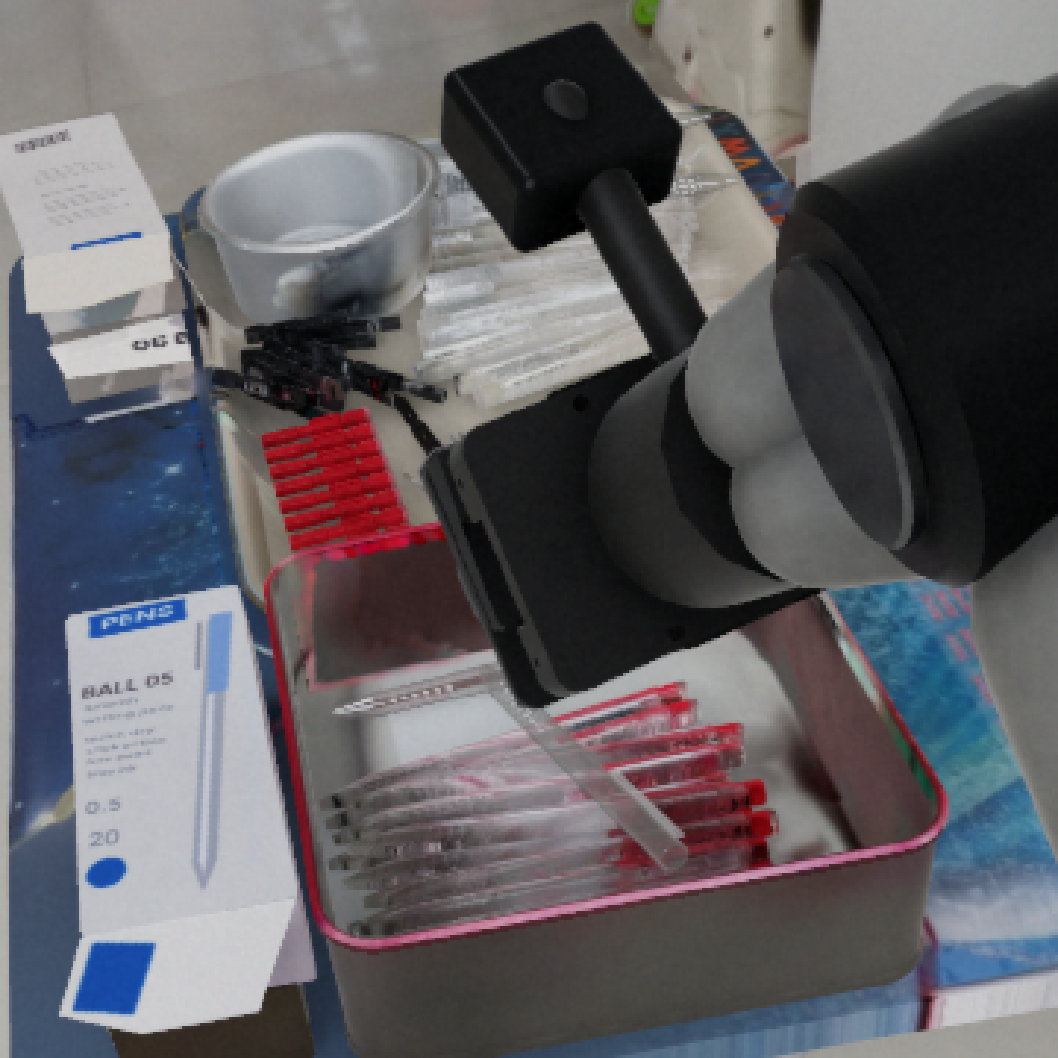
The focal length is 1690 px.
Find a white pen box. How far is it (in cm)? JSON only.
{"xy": [168, 886], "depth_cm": 46.1}
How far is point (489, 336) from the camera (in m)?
0.748
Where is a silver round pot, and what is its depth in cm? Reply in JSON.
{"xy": [374, 233], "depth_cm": 74.9}
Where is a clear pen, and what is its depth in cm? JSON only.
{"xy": [430, 809], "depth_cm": 53.8}
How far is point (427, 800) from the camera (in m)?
0.542
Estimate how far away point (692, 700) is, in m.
0.568
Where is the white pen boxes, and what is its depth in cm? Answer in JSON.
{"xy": [72, 166], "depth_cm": 79.8}
